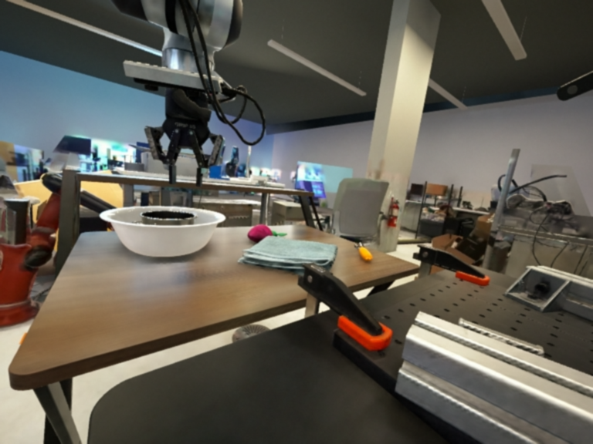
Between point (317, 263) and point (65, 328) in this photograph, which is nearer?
point (65, 328)

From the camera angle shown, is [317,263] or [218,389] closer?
[218,389]

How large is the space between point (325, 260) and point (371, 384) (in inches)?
10.80

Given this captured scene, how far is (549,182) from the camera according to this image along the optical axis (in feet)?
3.79

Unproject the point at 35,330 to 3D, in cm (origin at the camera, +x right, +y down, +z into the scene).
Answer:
(-24.5, 10.2, 22.0)

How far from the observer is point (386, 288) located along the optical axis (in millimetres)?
610

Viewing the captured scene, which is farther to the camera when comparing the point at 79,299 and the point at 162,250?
the point at 162,250

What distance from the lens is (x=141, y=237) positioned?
381 mm

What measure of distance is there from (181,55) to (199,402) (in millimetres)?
479

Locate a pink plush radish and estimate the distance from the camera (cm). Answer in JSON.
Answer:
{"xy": [262, 232], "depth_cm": 57.3}

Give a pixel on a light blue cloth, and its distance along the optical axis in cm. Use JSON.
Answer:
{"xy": [269, 252], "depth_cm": 45.2}

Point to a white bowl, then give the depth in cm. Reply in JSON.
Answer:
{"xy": [134, 237], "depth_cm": 38.2}

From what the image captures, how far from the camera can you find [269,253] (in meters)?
0.45

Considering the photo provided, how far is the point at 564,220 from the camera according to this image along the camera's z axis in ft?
3.15

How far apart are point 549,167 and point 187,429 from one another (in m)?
1.70

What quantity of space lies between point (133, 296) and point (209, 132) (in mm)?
314

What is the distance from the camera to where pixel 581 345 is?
0.708 ft

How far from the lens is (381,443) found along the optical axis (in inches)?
4.94

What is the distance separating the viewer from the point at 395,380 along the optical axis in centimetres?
15.3

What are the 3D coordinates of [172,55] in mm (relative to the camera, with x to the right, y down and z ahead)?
(-206, -279, 392)
